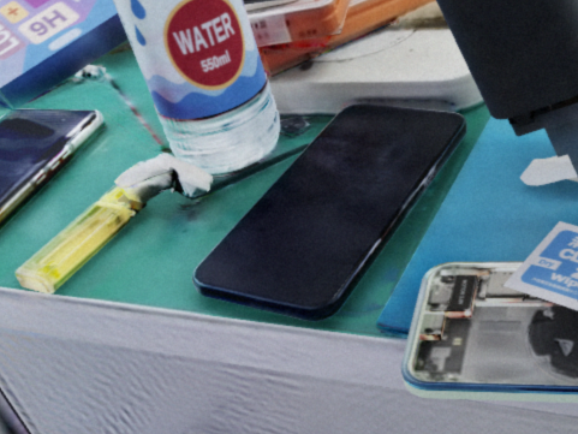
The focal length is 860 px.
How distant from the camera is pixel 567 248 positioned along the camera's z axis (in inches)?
13.10

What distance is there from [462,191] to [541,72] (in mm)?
122

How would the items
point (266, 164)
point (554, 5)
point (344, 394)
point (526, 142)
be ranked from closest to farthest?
1. point (554, 5)
2. point (344, 394)
3. point (526, 142)
4. point (266, 164)

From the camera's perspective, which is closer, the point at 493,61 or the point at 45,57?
the point at 493,61

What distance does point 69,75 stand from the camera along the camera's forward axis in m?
0.638

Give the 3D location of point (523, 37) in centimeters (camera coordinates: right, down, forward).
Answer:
(8.2, -6.3, 30.2)

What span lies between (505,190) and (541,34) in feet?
0.421

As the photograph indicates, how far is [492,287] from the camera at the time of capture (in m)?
0.353

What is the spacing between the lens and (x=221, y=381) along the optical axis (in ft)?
1.395

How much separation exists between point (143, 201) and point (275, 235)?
0.086 m

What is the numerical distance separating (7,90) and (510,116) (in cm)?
40.5

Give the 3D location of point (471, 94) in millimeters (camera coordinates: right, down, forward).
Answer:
(103, -69, 484)

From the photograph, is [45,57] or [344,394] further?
[45,57]

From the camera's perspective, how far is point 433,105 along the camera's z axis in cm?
48.8

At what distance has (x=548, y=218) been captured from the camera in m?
0.390

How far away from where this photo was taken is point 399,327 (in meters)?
0.355

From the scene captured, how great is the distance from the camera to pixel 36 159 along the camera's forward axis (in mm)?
539
